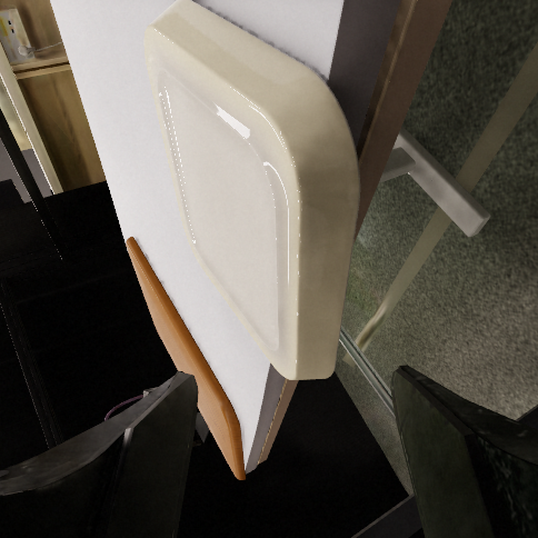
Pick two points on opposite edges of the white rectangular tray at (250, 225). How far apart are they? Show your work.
Real size ≈ 14.6 cm
Edge pixels: (231, 23), (313, 378)
Size in pixels = sqrt((313 - 231)^2 + (378 - 23)^2) = 364 px
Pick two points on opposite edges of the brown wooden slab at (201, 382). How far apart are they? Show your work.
Real size ≈ 37.7 cm
Edge pixels: (126, 241), (244, 461)
Size in pixels = sqrt((244 - 126)^2 + (461 - 241)^2) = 250 px
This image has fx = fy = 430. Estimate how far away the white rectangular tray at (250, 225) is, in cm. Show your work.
Depth = focal length * real size / size in pixels = 430 * 14.6 / 364 = 17.2 cm
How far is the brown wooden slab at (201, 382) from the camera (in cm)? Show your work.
Depth = focal length * real size / size in pixels = 430 * 37.7 / 250 = 64.8 cm
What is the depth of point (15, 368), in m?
1.547
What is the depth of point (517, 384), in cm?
99.8
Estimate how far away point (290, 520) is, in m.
1.533
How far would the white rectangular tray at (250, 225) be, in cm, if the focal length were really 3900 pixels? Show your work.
Depth = focal length * real size / size in pixels = 3900 * 14.6 / 364 = 156.4 cm
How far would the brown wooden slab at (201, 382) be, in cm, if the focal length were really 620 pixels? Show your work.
Depth = focal length * real size / size in pixels = 620 * 37.7 / 250 = 93.5 cm
